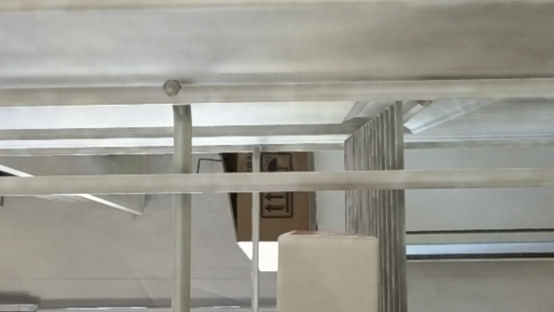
<question>How far does the spot at <165, 121> lie from the point of view of this shot?</question>
<answer>33.8 centimetres.</answer>
<question>How far does the spot at <86, 286> lie from the point of view of this shot?</question>
<answer>170.5 centimetres.</answer>
<question>How far does the spot at <310, 261> lie from the point of view of this shot?</question>
<answer>11.6 centimetres.</answer>
